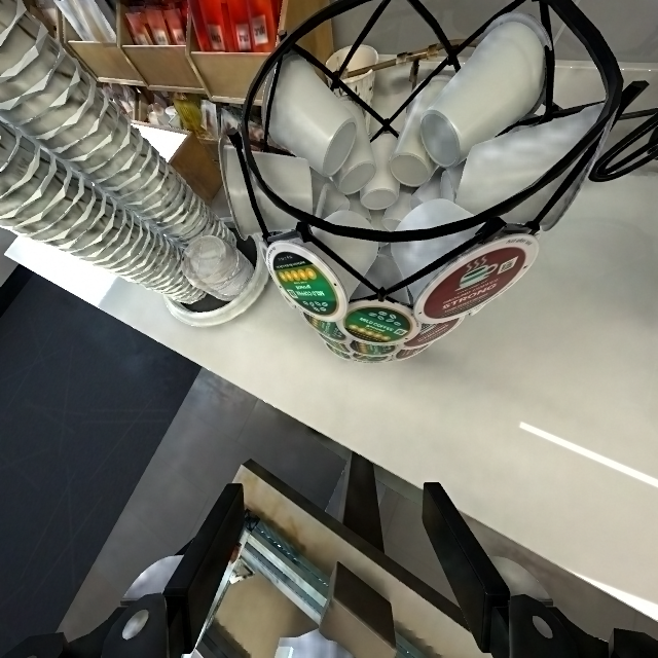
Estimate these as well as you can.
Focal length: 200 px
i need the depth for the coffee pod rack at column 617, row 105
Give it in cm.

Around 6.5 cm.

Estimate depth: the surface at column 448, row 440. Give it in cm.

About 27.6 cm from the camera.

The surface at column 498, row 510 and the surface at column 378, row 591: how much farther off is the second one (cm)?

It's 10.9 cm farther away.

